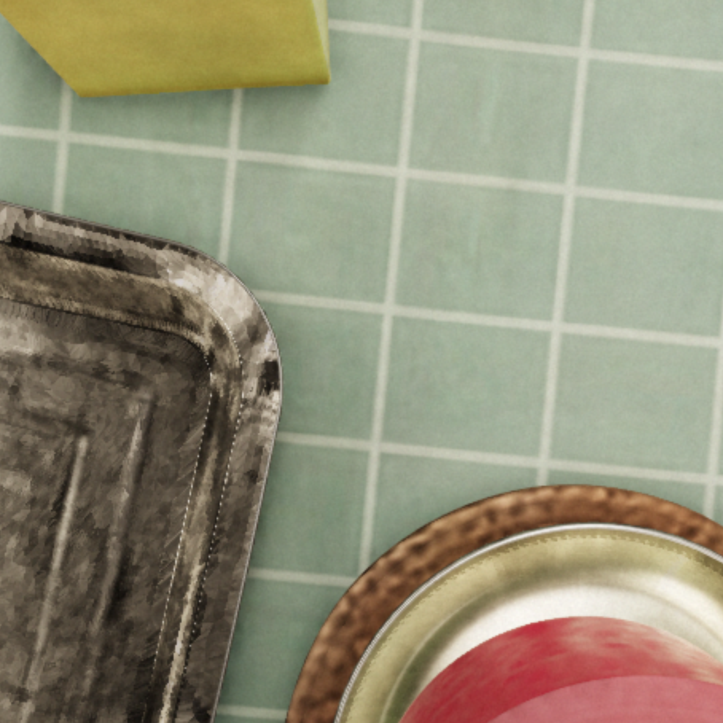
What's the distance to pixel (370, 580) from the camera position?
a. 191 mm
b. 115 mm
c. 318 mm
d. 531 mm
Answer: a
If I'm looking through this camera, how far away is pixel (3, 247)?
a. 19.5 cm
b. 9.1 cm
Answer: a
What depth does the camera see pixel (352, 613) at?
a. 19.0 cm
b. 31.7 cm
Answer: a
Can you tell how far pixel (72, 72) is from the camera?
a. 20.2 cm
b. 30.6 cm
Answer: a
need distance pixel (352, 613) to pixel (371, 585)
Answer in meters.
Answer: 0.010 m
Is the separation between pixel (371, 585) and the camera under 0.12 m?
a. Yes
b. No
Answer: b
